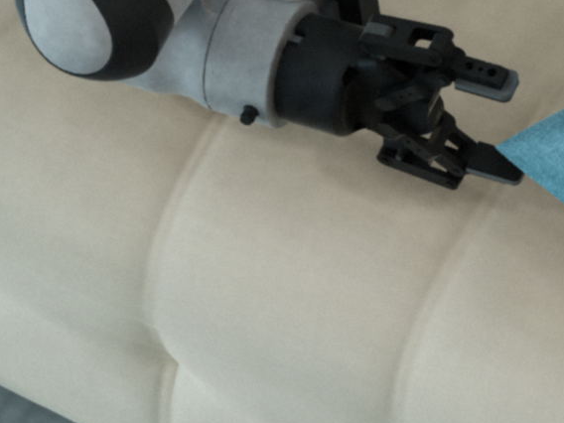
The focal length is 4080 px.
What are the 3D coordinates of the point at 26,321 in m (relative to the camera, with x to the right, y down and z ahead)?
(-0.187, 0.080, 2.982)

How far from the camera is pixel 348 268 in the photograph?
9.076 feet

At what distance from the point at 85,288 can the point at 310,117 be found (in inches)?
10.58

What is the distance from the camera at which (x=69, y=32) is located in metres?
2.601

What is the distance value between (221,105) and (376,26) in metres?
0.133

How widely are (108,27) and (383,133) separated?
0.228 m

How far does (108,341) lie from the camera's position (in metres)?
2.937

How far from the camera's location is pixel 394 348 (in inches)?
108.49

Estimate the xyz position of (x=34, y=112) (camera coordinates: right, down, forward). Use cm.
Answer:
(-17.3, -6.9, 285.3)

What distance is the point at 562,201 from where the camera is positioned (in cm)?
265.3

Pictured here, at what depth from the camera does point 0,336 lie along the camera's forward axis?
118.81 inches

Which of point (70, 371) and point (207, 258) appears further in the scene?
point (70, 371)

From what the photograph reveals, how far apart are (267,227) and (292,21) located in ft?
0.550

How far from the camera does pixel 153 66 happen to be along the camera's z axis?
107.00 inches

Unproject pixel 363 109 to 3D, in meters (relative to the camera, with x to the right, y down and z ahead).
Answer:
(0.054, -0.068, 2.706)

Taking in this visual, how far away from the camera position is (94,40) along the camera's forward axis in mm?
2598

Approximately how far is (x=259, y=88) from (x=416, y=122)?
106 millimetres

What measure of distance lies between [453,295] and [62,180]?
0.299 meters

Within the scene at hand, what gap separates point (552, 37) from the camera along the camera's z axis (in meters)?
2.838
